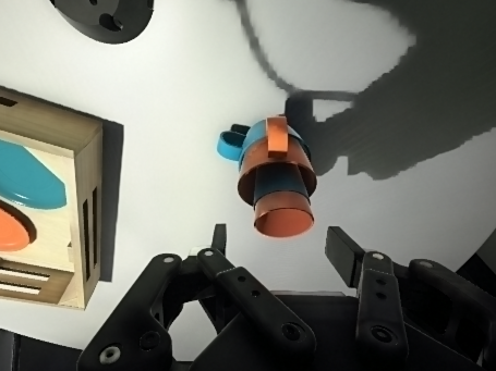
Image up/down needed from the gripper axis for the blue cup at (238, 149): Up
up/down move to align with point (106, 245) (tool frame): Down 0.087 m
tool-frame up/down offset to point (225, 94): Up 0.097 m
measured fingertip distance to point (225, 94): 0.120 m
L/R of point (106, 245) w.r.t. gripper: Left
